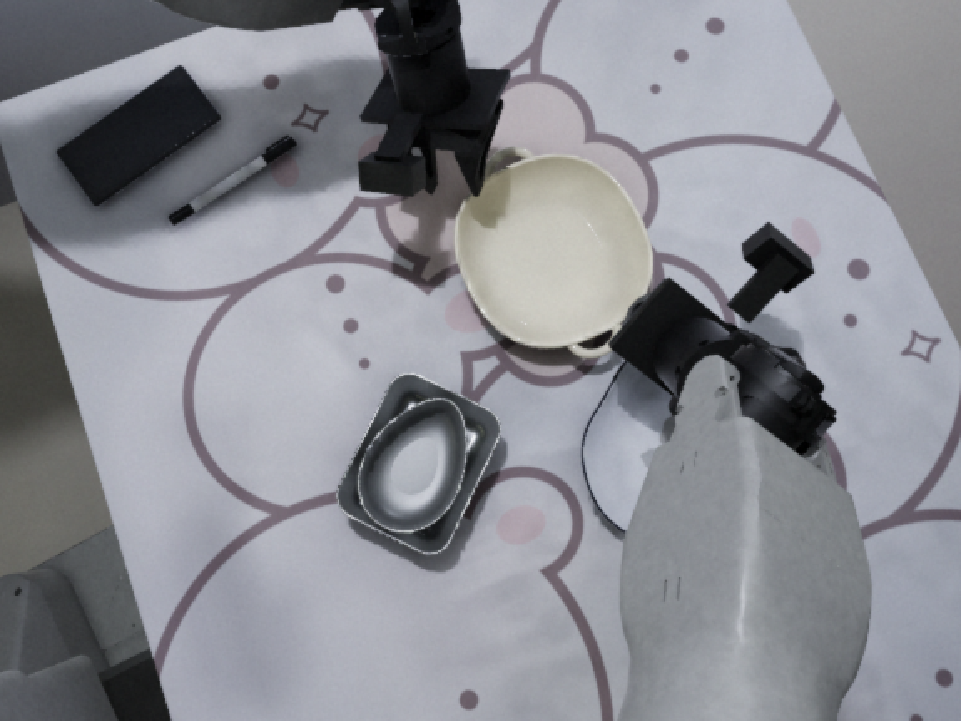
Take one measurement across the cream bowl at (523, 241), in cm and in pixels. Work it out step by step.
Physical span ≈ 17.3 cm
Opposite edges: (503, 334), (602, 167)
Apparent span = √((602 - 503)² + (334 - 167)²) = 194 px
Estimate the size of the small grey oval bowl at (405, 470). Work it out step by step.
Physical span ≈ 11.2 cm
Opposite edges: (369, 515), (464, 420)
Apparent span = √((464 - 369)² + (515 - 420)²) = 134 px
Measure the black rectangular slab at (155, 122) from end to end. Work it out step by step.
Physical span ≈ 14.9 cm
Opposite edges: (75, 179), (201, 90)
Apparent span = √((201 - 75)² + (179 - 90)²) = 154 px
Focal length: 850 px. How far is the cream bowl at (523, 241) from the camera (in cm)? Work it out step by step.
Depth = focal length · physical span / apparent span = 850 · 17.3 / 194 = 75.8 cm
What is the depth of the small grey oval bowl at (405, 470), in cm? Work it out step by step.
Depth = focal length · physical span / apparent span = 850 · 11.2 / 134 = 71.0 cm
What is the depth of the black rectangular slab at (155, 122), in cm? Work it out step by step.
Depth = focal length · physical span / apparent span = 850 · 14.9 / 154 = 82.2 cm
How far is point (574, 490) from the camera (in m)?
0.753
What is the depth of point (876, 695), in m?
0.714
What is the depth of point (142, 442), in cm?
77.4
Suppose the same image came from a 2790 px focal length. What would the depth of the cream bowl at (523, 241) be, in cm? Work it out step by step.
Depth = focal length · physical span / apparent span = 2790 · 17.3 / 194 = 248.8 cm
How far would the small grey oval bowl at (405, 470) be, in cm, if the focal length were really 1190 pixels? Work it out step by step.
Depth = focal length · physical span / apparent span = 1190 · 11.2 / 134 = 99.5 cm
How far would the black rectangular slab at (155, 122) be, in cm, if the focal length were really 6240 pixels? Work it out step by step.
Depth = focal length · physical span / apparent span = 6240 · 14.9 / 154 = 603.7 cm
